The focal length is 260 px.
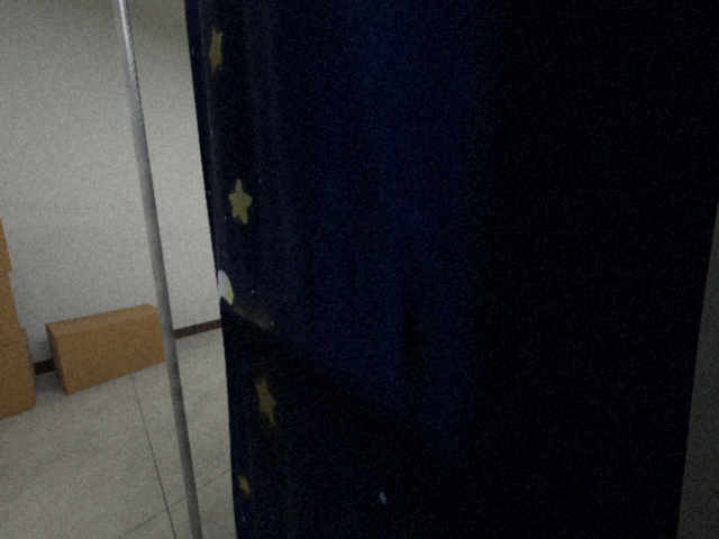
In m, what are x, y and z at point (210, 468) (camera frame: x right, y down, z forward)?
(-0.585, 0.783, 1.026)

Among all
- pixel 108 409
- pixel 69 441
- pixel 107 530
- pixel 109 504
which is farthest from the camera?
pixel 108 409

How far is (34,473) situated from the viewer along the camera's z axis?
103.6 centimetres

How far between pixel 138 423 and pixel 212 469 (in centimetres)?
58.8

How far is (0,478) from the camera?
101.7cm

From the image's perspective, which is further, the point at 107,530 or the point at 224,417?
the point at 224,417

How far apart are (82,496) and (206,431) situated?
40.1 cm

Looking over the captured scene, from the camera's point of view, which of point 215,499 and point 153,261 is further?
point 215,499

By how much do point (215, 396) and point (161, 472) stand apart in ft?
1.569

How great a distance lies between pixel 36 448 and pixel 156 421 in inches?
17.64

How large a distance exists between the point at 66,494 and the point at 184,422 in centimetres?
77.9

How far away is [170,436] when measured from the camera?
1.205 m

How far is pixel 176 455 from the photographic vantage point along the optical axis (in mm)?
1097

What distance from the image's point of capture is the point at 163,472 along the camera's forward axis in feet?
3.344

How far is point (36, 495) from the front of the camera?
0.943 m

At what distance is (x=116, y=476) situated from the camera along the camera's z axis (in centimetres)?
100.8

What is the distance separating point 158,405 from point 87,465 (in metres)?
0.370

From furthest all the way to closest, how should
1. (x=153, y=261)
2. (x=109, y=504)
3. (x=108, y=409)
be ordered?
(x=108, y=409) > (x=109, y=504) > (x=153, y=261)

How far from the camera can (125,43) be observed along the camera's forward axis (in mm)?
548

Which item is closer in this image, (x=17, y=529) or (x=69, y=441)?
(x=17, y=529)

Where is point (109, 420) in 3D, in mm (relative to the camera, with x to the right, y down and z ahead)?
(-1269, 767, 1327)

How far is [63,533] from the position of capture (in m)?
0.815

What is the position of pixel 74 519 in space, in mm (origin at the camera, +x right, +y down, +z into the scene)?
(-934, 820, 857)
